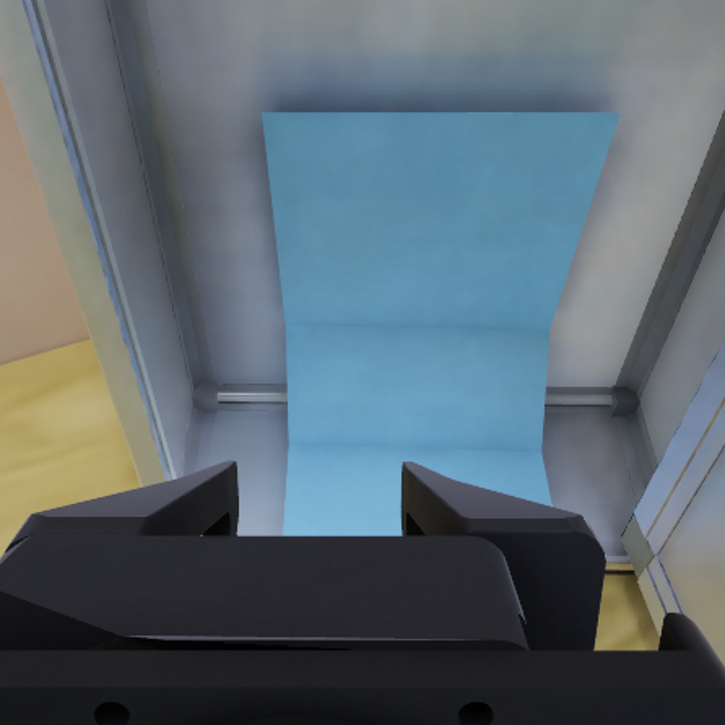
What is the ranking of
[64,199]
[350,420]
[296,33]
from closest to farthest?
[64,199]
[296,33]
[350,420]

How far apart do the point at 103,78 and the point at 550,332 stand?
192 mm

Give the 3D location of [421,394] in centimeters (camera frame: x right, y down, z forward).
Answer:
(2.4, 1.3, 32.6)

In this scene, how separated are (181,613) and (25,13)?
0.108 m

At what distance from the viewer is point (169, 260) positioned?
0.290m

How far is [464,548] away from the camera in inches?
4.33

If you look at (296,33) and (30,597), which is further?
(296,33)

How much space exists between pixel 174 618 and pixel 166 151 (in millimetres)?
191

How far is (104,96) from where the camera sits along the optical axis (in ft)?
0.708

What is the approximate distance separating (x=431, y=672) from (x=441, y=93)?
194mm

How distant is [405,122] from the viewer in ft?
0.781

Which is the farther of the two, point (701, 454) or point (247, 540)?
point (701, 454)

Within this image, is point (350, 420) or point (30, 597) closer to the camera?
point (30, 597)

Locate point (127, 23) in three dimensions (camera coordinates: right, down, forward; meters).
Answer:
(-0.066, -0.096, 0.226)

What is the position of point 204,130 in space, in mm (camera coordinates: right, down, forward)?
(-50, -73, 254)

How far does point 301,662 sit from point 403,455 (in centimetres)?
24.1

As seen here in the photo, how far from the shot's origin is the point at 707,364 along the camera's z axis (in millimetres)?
280

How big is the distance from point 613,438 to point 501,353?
0.215ft

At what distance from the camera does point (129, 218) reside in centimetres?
24.1

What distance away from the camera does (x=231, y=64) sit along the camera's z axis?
0.777 ft

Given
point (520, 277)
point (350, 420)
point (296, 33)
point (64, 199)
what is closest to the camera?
point (64, 199)

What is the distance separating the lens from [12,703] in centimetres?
8.7

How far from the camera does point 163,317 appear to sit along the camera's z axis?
287 millimetres
